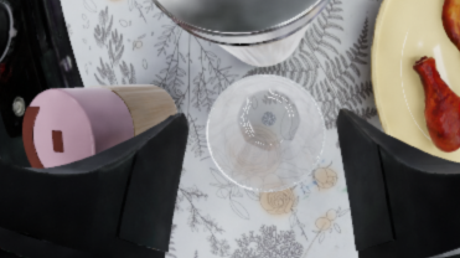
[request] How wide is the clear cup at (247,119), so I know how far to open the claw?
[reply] 2.4 inches
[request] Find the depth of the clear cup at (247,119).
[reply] 8.3 inches
